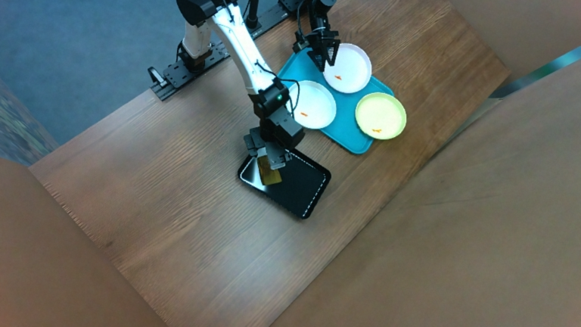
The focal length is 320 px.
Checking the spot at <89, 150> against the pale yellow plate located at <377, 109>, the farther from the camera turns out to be the pale yellow plate located at <377, 109>.
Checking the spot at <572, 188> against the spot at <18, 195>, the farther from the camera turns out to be the spot at <18, 195>.
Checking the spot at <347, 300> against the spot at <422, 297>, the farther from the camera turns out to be the spot at <347, 300>.
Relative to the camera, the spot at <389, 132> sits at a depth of 114.4 centimeters.
